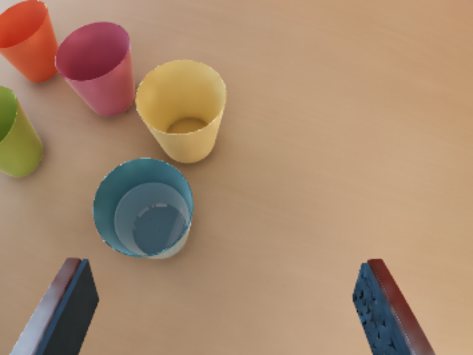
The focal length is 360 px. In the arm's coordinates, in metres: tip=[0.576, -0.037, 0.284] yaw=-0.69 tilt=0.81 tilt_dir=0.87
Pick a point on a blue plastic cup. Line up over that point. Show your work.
Blue plastic cup: at (152, 191)
Where the gripper would land: (223, 301)
Gap right in the picture ≈ -0.058 m
Gap up in the picture ≈ 0.088 m
Picture right, in the arm's axes = (cos(yaw), sin(yaw)) = (cos(-0.69), sin(-0.69)) = (0.771, -0.637)
Picture up, in the arm's axes = (-sin(yaw), cos(yaw)) = (0.637, 0.771)
Move = gap right · picture right + gap up · picture up = -0.058 · (0.771, -0.637) + 0.088 · (0.637, 0.771) = (0.011, 0.105) m
Target = tip + move = (0.576, -0.037) + (0.011, 0.105) = (0.587, 0.068) m
Distance to move = √(0.011² + 0.105²) = 0.106 m
Lined up before moving (within 0.02 m)? 0.106 ≥ 0.02, so no
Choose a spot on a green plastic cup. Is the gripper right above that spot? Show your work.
Green plastic cup: at (8, 136)
Where the gripper would land: (223, 301)
Gap right in the picture ≈ -0.191 m
Gap up in the picture ≈ 0.124 m
Picture right, in the arm's axes = (cos(yaw), sin(yaw)) = (cos(-0.69), sin(-0.69)) = (0.771, -0.637)
Picture up, in the arm's axes = (-sin(yaw), cos(yaw)) = (0.637, 0.771)
Move = gap right · picture right + gap up · picture up = -0.191 · (0.771, -0.637) + 0.124 · (0.637, 0.771) = (-0.068, 0.217) m
Target = tip + move = (0.576, -0.037) + (-0.068, 0.217) = (0.508, 0.180) m
Distance to move = √((-0.068)² + 0.217²) = 0.227 m
Lined up (within 0.02 m)? 0.227 ≥ 0.02, so no
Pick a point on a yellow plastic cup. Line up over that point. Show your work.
Yellow plastic cup: at (199, 92)
Where the gripper would land: (223, 301)
Gap right in the picture ≈ -0.023 m
Gap up in the picture ≈ 0.188 m
Picture right, in the arm's axes = (cos(yaw), sin(yaw)) = (cos(-0.69), sin(-0.69)) = (0.771, -0.637)
Picture up, in the arm's axes = (-sin(yaw), cos(yaw)) = (0.637, 0.771)
Move = gap right · picture right + gap up · picture up = -0.023 · (0.771, -0.637) + 0.188 · (0.637, 0.771) = (0.102, 0.160) m
Target = tip + move = (0.576, -0.037) + (0.102, 0.160) = (0.678, 0.123) m
Distance to move = √(0.102² + 0.160²) = 0.190 m
Lined up before moving (within 0.02 m)? 0.190 ≥ 0.02, so no
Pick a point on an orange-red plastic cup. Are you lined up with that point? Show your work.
Orange-red plastic cup: at (36, 63)
Where the gripper would land: (223, 301)
Gap right in the picture ≈ -0.212 m
Gap up in the picture ≈ 0.238 m
Picture right, in the arm's axes = (cos(yaw), sin(yaw)) = (cos(-0.69), sin(-0.69)) = (0.771, -0.637)
Picture up, in the arm's axes = (-sin(yaw), cos(yaw)) = (0.637, 0.771)
Move = gap right · picture right + gap up · picture up = -0.212 · (0.771, -0.637) + 0.238 · (0.637, 0.771) = (-0.012, 0.319) m
Target = tip + move = (0.576, -0.037) + (-0.012, 0.319) = (0.564, 0.282) m
Distance to move = √((-0.012)² + 0.319²) = 0.319 m
Lined up (within 0.02 m)? 0.319 ≥ 0.02, so no
